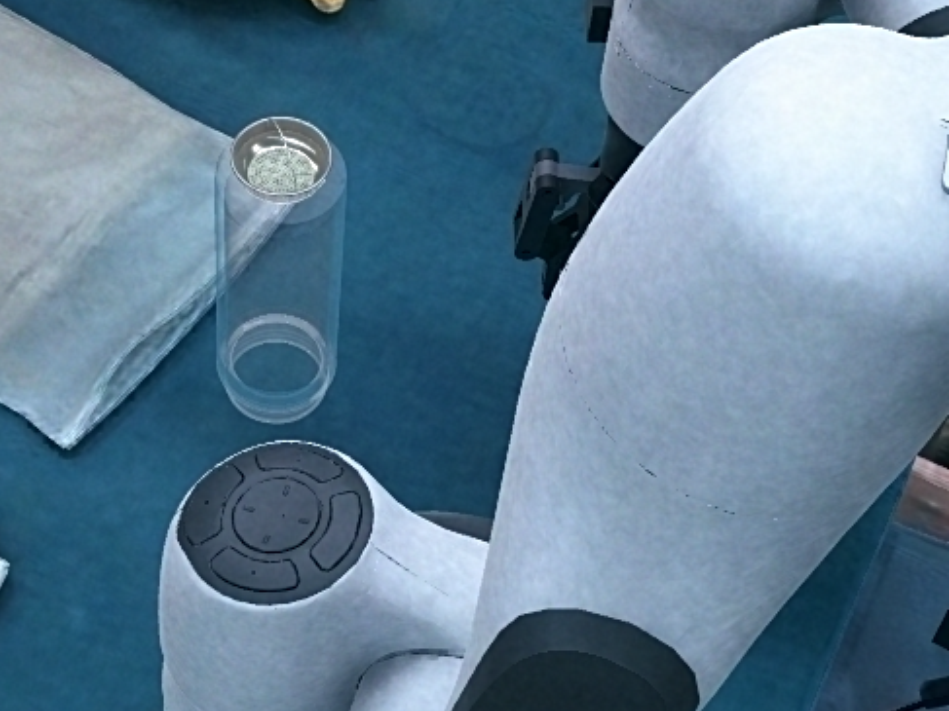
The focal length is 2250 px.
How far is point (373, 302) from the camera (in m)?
1.320
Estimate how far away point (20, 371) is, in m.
1.272
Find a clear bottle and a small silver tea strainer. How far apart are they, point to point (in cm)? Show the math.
Clear bottle: pixel (260, 240), depth ≈ 112.4 cm
Small silver tea strainer: pixel (285, 164), depth ≈ 113.5 cm
Gap in the image plane ≈ 4.0 cm
Depth gap = 113.5 - 112.4 = 1.1 cm
Straight-line distance = √(gap in the image plane² + depth gap²) = √(4.0² + 1.1²) = 4.1 cm
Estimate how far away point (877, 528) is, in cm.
123.9
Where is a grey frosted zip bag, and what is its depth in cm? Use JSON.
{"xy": [34, 205], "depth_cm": 133.0}
